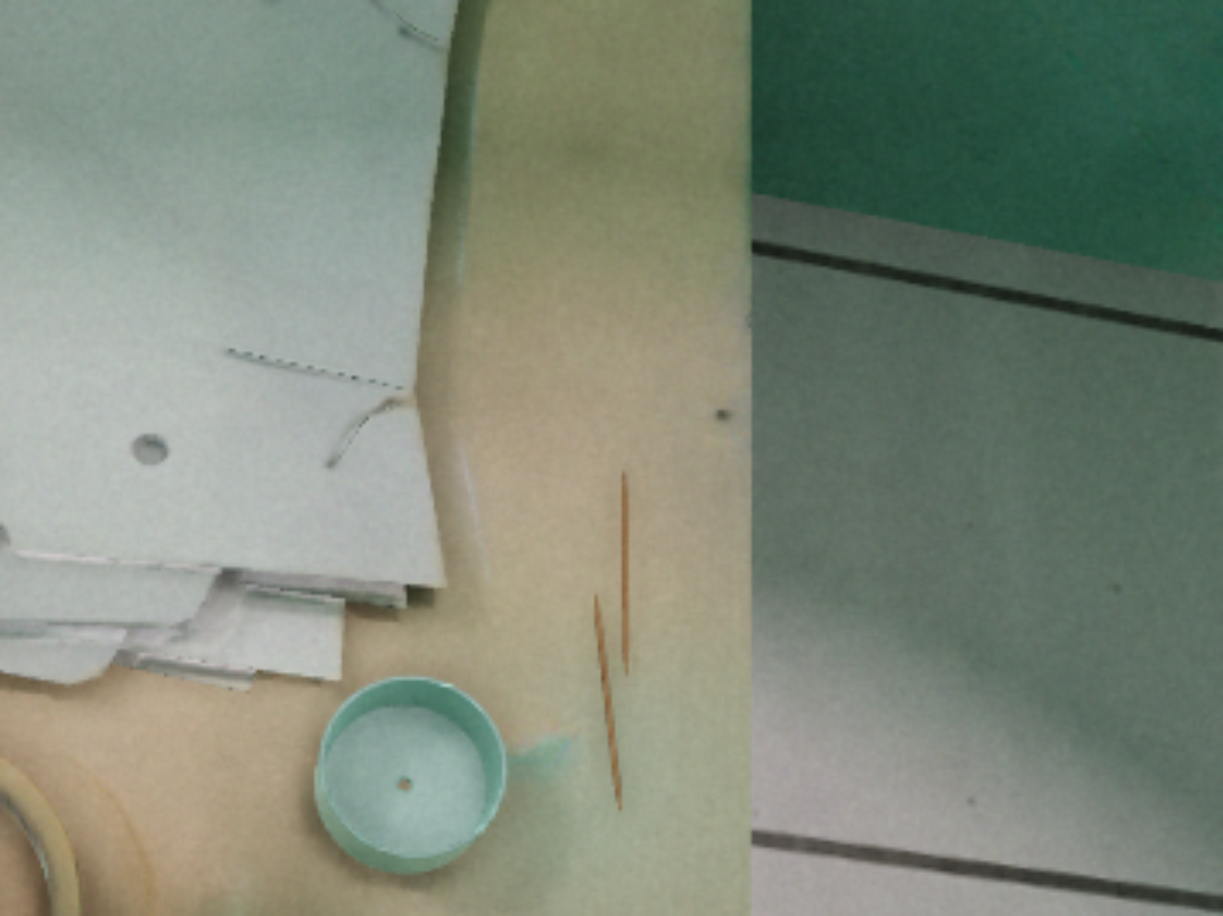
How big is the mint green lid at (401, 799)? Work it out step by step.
True span ≈ 5.1 cm
Endpoints: (379, 867), (441, 680)
Span in pixels = sqrt((441 - 379)^2 + (867 - 680)^2) = 197 px
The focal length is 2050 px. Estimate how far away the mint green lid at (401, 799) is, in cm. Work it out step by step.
Depth = focal length * true span / span in pixels = 2050 * 5.1 / 197 = 53.1 cm
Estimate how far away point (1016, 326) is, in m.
0.995
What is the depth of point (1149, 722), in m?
0.928
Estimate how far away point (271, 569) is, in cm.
54.1
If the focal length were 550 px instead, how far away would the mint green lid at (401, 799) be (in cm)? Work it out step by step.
Depth = focal length * true span / span in pixels = 550 * 5.1 / 197 = 14.2 cm
